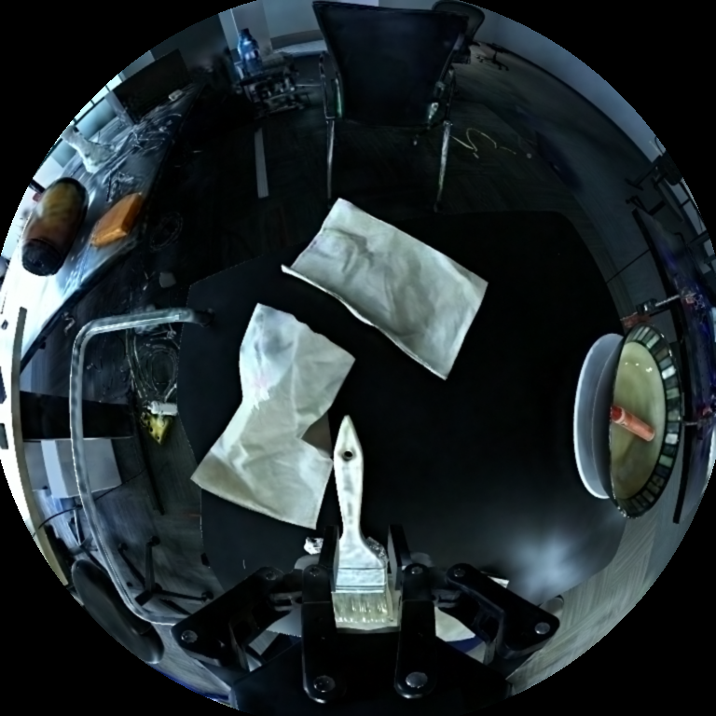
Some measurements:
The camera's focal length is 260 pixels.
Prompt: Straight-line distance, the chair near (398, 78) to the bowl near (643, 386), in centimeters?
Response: 103.7 centimeters

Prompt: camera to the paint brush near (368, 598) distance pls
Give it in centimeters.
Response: 14.7 centimeters

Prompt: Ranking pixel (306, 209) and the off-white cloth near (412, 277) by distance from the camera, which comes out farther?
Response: pixel (306, 209)

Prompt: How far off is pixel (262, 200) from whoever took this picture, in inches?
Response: 42.9 inches

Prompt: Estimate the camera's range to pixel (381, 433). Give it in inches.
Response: 7.5 inches

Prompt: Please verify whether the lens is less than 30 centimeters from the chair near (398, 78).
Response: nope

